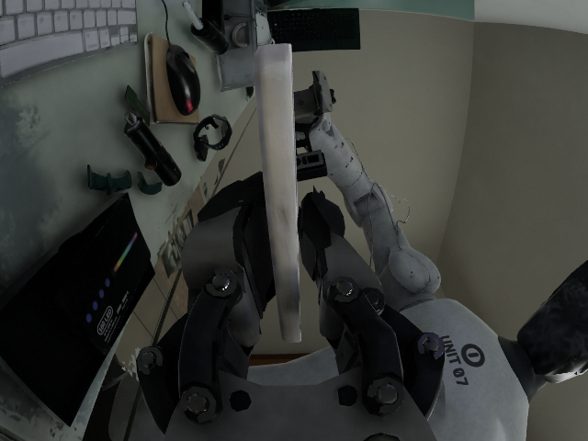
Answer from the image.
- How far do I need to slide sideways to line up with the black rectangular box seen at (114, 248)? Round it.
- 14 centimetres left
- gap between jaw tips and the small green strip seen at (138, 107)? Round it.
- Approx. 25 centimetres
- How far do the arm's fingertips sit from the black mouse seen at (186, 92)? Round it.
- Approx. 30 centimetres
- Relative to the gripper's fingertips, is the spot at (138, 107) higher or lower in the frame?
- Higher
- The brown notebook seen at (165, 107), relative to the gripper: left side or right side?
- Left
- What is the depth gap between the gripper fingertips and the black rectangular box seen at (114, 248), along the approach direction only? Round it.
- Approx. 4 centimetres
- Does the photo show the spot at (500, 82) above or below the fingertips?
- Above
